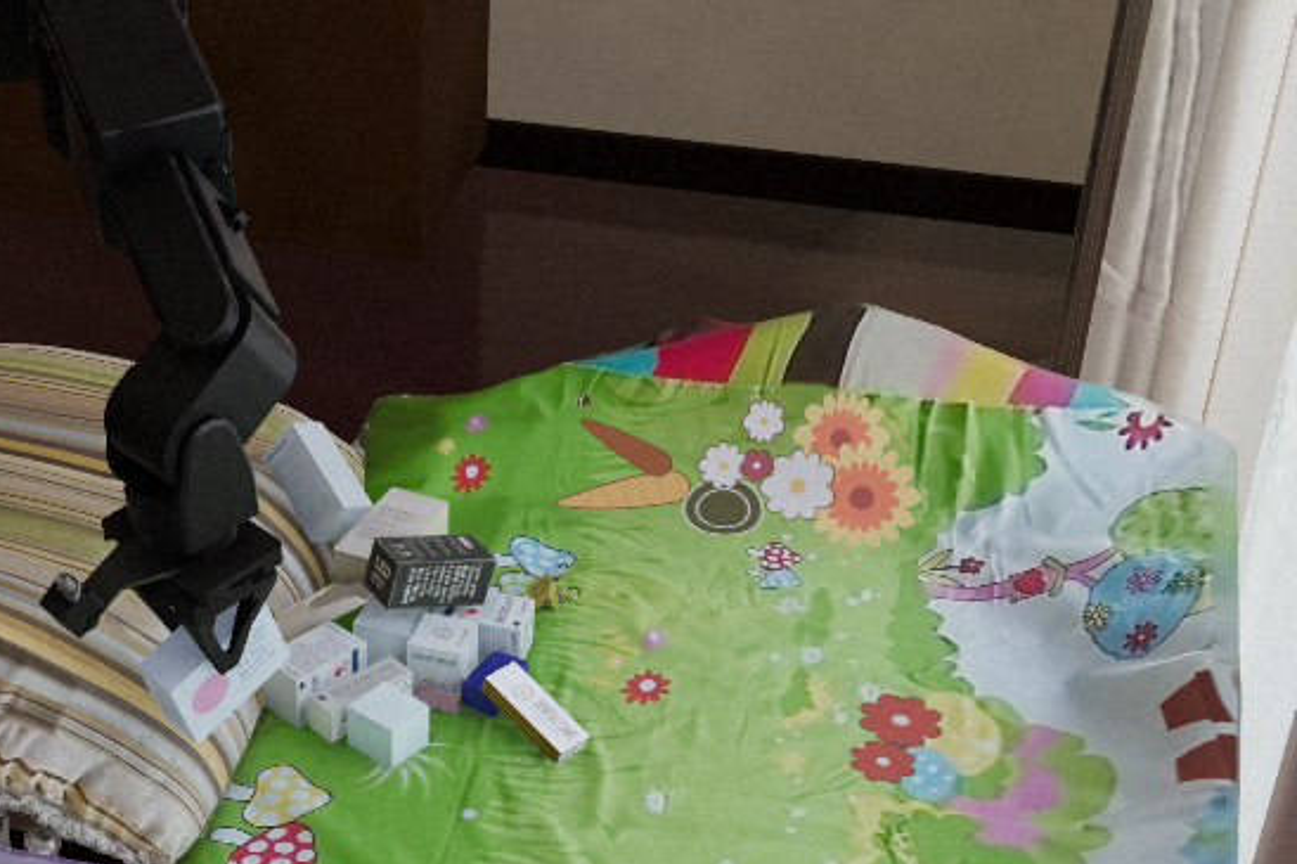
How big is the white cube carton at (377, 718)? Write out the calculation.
True size ≈ 6.1 cm
Edges: (350, 704), (426, 745)
Size in the image = √((426 - 350)² + (745 - 704)²) = 86 px
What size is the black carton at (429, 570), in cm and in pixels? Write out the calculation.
True size ≈ 9.4 cm
Edges: (364, 574), (494, 568)
Size in the image = √((494 - 364)² + (574 - 568)²) = 130 px
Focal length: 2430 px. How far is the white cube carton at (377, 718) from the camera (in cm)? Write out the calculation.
Depth = focal length × true size / size in the image = 2430 × 6.1 / 86 = 172.4 cm
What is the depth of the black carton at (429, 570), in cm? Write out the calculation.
Depth = focal length × true size / size in the image = 2430 × 9.4 / 130 = 175.7 cm
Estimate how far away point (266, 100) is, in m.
3.351
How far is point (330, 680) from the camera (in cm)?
169.7
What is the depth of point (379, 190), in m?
3.385
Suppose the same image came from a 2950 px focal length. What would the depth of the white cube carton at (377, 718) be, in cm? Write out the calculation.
Depth = focal length × true size / size in the image = 2950 × 6.1 / 86 = 209.2 cm
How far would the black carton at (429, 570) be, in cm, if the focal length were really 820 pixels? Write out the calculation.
Depth = focal length × true size / size in the image = 820 × 9.4 / 130 = 59.3 cm
